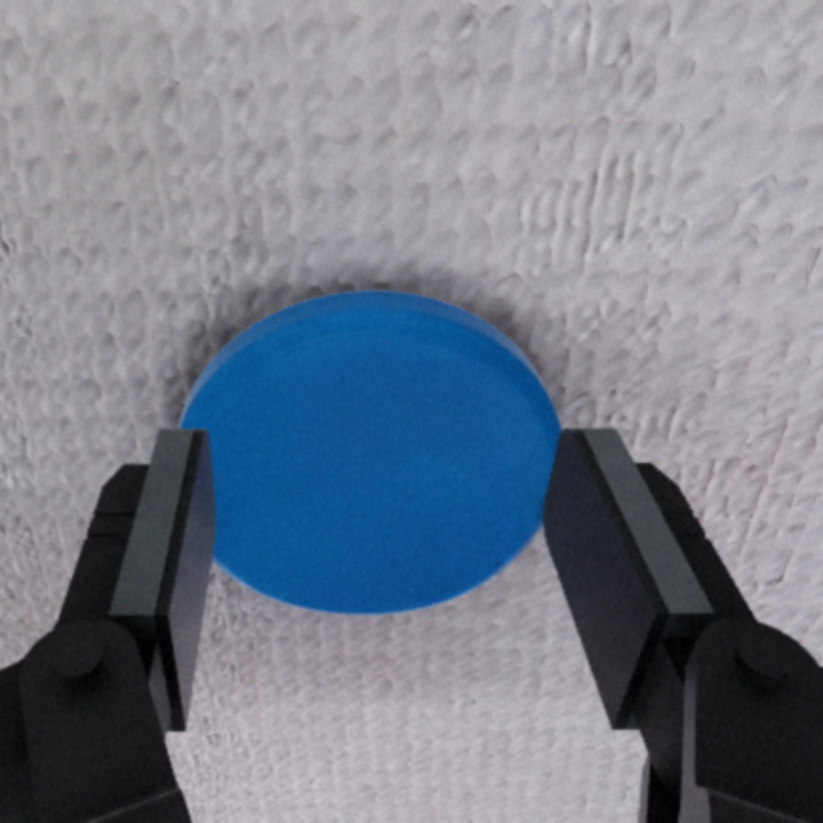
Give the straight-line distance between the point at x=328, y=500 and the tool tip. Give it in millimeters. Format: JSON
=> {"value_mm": 92}
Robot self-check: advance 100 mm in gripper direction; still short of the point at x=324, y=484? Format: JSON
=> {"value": false}
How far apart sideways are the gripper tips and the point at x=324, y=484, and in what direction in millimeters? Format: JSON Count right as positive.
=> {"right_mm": -7}
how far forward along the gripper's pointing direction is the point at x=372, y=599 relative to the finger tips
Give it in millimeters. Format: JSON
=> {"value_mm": 67}
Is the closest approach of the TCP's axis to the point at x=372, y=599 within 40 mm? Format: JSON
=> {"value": false}
